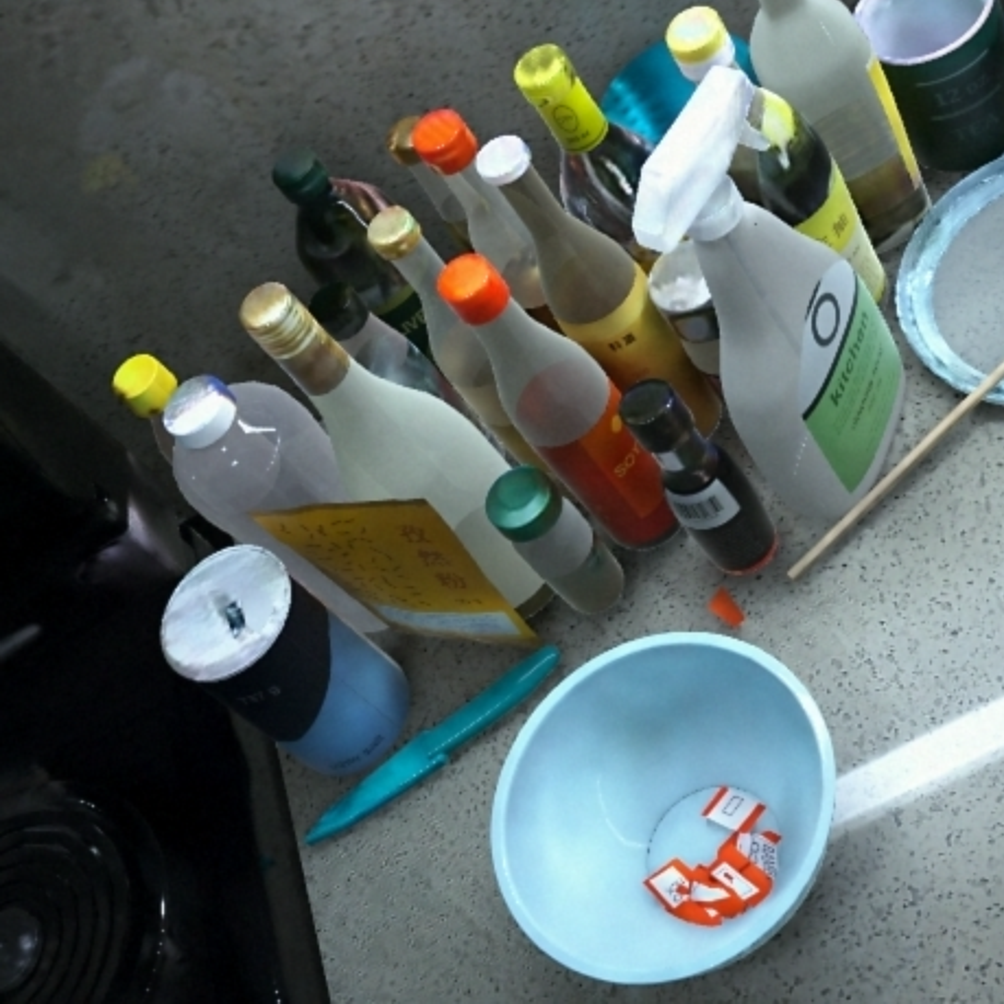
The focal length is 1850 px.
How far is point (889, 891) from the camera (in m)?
0.936
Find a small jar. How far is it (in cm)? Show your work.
Pixel: (596, 580)
Edges: (549, 585), (601, 538)
Apparent span = √((601 - 549)² + (585 - 538)²) = 70 px
True span ≈ 4.0 cm
Depth = focal length · true span / apparent span = 1850 · 4.0 / 70 = 105.7 cm
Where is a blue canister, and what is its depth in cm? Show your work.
Pixel: (357, 714)
Edges: (184, 577), (384, 753)
Apparent span = √((384 - 184)² + (753 - 577)²) = 266 px
True span ≈ 16.2 cm
Depth = focal length · true span / apparent span = 1850 · 16.2 / 266 = 112.7 cm
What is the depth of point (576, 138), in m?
1.001
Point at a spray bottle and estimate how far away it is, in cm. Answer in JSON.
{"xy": [777, 337], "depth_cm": 96.1}
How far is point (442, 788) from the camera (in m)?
1.085
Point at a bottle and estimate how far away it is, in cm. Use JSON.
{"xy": [521, 357], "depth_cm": 96.9}
